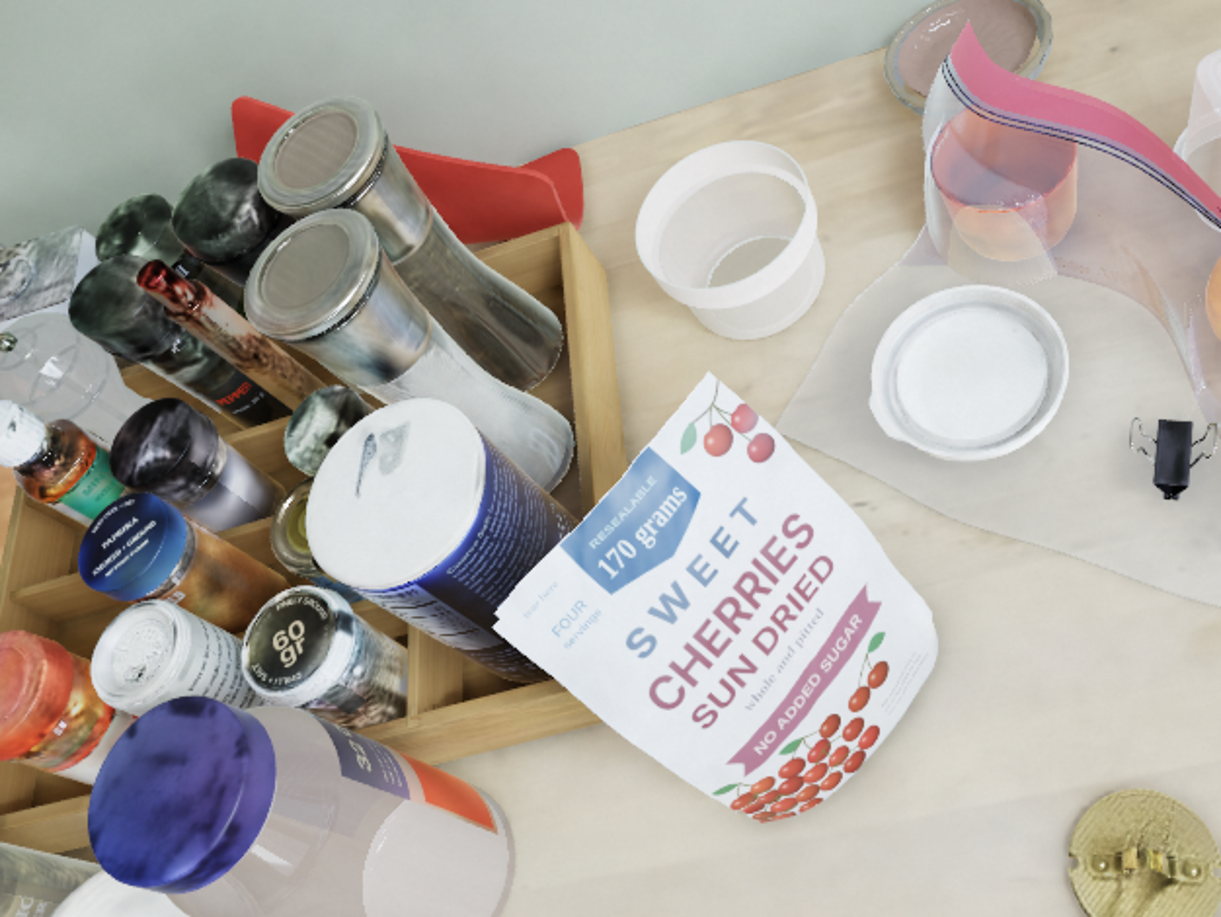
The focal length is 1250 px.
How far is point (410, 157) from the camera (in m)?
0.654
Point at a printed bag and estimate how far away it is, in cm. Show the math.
Pixel: (740, 580)
Endpoints: (631, 741), (844, 502)
Span in the image = √((844 - 631)² + (741 - 502)²) = 320 px
Real span ≈ 12.4 cm
Depth = focal length · real span / span in the image = 1250 · 12.4 / 320 = 48.4 cm
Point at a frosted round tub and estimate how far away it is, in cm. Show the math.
Pixel: (740, 213)
Endpoints: (691, 154), (779, 331)
Span in the image = √((779 - 691)² + (331 - 154)²) = 198 px
Real span ≈ 10.6 cm
Depth = focal length · real span / span in the image = 1250 · 10.6 / 198 = 66.9 cm
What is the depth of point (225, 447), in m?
0.668
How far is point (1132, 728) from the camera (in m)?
0.523
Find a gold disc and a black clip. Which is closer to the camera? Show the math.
Gold disc: pixel (1171, 861), depth ≈ 49.0 cm
Black clip: pixel (1175, 445), depth ≈ 55.6 cm
Depths: 49.0 < 55.6
Closer: gold disc
